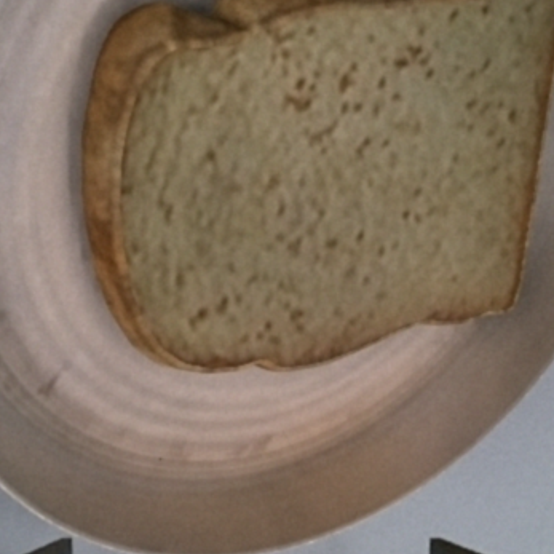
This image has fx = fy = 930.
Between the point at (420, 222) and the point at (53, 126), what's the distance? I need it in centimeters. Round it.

11 centimetres

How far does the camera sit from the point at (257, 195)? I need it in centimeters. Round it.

24 centimetres

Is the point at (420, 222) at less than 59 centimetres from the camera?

yes

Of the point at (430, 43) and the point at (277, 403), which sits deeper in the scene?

the point at (277, 403)

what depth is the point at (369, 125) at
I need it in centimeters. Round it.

25 centimetres

